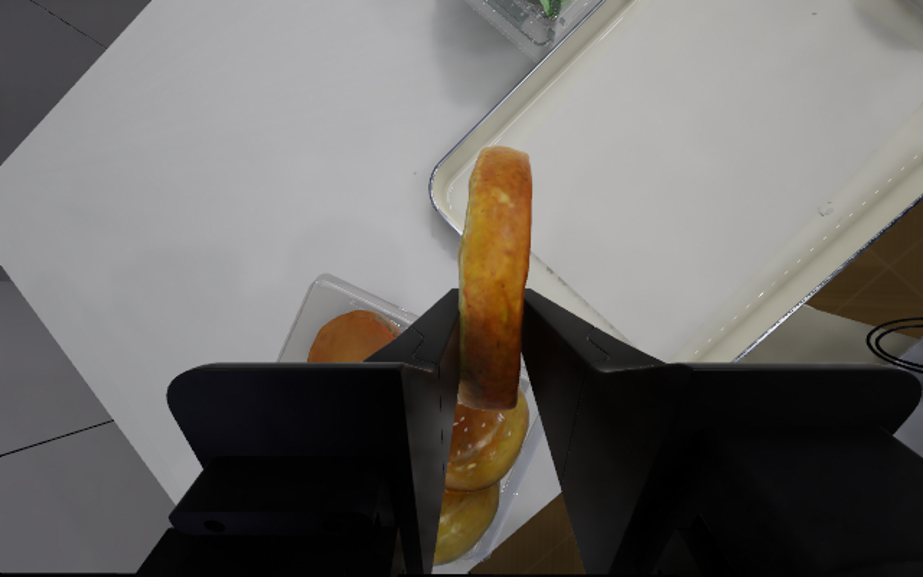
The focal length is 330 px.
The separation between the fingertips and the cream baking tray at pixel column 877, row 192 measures 33.7 cm.
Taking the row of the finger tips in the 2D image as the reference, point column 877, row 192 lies above it.
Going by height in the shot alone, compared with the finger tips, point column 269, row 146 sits higher.
